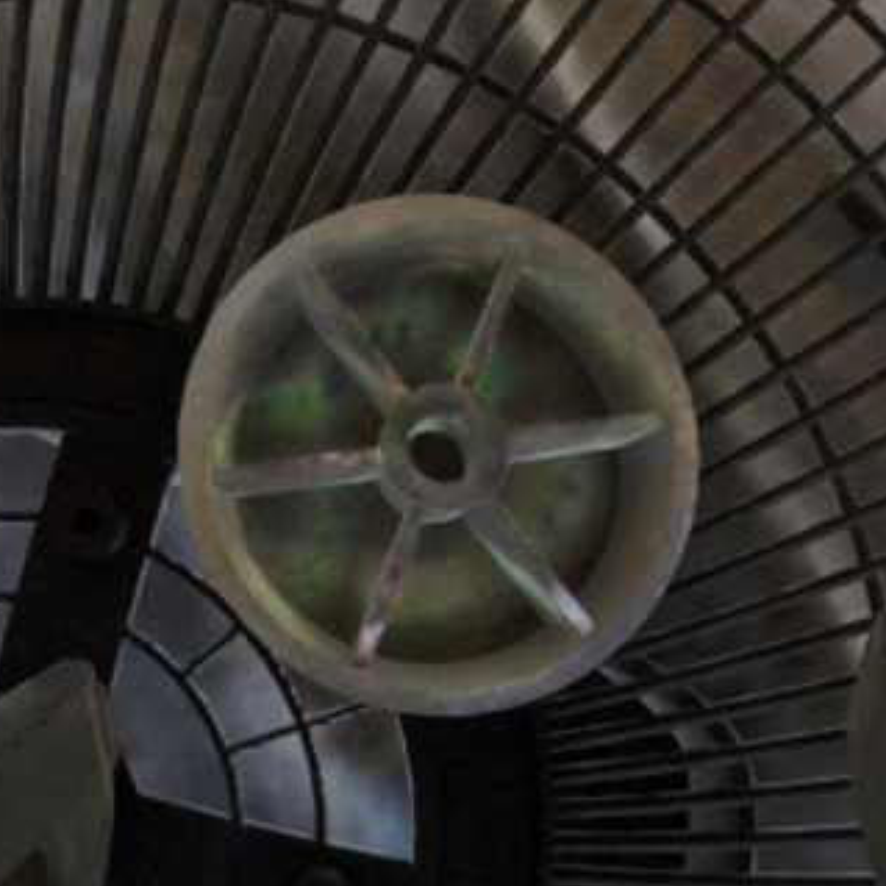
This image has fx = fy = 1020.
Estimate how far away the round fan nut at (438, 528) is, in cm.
10.4
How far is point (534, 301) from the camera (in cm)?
11.7
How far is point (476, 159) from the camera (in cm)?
12.6
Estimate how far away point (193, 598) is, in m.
0.14
